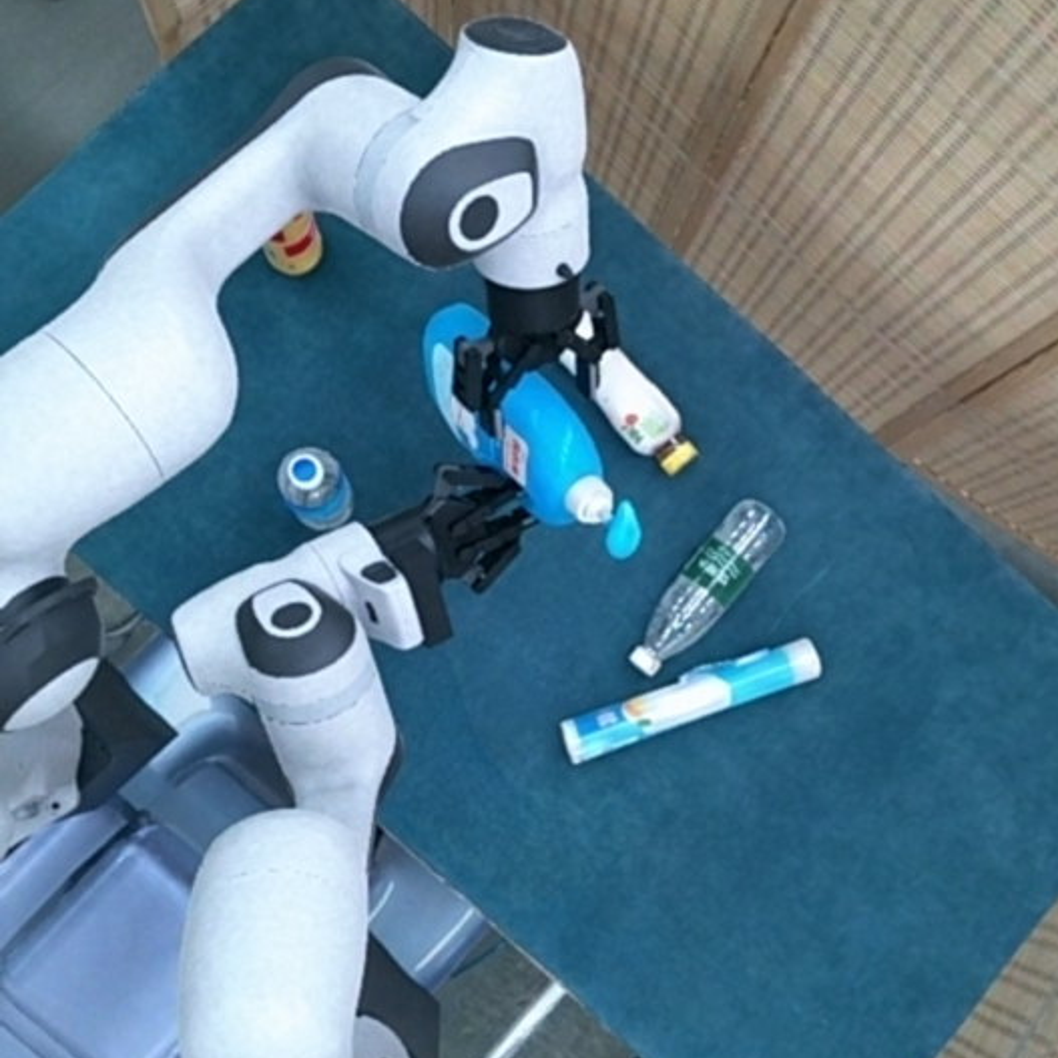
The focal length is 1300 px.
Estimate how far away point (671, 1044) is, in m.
1.438
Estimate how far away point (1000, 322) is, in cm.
165.4
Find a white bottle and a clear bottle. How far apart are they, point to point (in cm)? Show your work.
White bottle: at (635, 394), depth ≈ 144.0 cm
Clear bottle: at (735, 539), depth ≈ 144.0 cm
Difference across the image ≈ 19.5 cm
Depth difference = 144.0 − 144.0 = 0.0 cm
Distance = √(difference across the image² + depth difference²) = √(19.5² + 0.0²) = 19.5 cm
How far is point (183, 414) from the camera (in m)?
0.753
